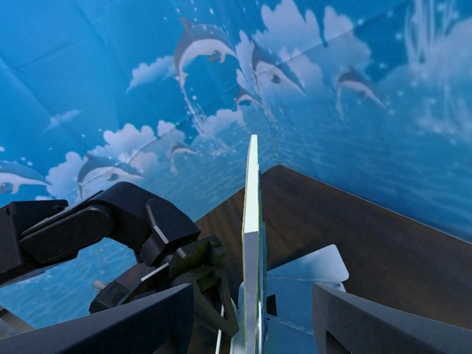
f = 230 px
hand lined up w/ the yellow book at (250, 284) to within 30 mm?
Yes
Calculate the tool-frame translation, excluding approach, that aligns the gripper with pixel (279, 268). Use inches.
1.5 to the right, 4.7 down
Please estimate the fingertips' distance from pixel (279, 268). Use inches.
11.7
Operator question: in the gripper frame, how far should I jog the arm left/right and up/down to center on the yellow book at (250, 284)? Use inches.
0.1 to the left, 0.4 down
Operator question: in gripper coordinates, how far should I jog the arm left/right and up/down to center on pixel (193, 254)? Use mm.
70 to the left, 62 down
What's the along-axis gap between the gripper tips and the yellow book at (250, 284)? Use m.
0.029
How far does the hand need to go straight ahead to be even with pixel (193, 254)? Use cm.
18.5
